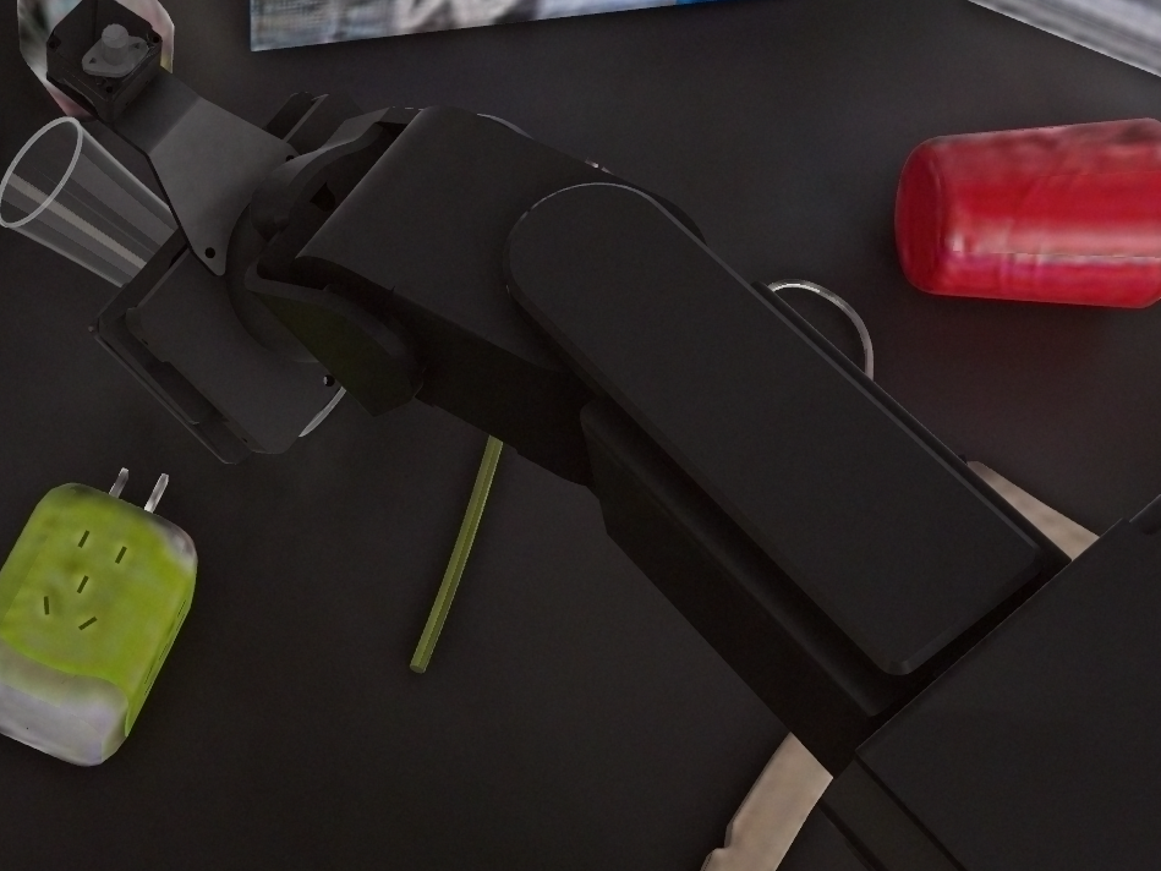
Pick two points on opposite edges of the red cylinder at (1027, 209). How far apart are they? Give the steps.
True size: about 6.6 cm
Edge pixels: (1027, 128), (1027, 300)
Size in the image = 300 - 128 = 172 px
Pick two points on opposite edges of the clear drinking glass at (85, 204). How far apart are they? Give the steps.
True size: about 4.0 cm
Edge pixels: (46, 246), (122, 165)
Size in the image = sqrt((122 - 46)^2 + (246 - 165)^2) = 111 px
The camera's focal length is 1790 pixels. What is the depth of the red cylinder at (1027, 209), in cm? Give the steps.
Distance = focal length * true size / size in the image = 1790 * 6.6 / 172 = 68.7 cm
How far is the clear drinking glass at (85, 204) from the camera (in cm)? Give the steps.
Distance = focal length * true size / size in the image = 1790 * 4.0 / 111 = 64.5 cm
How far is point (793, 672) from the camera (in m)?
0.40
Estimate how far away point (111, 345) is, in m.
0.56
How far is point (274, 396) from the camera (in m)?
0.56
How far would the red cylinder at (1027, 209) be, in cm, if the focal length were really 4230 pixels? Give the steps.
Distance = focal length * true size / size in the image = 4230 * 6.6 / 172 = 162.3 cm
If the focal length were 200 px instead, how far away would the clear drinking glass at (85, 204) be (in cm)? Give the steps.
Distance = focal length * true size / size in the image = 200 * 4.0 / 111 = 7.2 cm
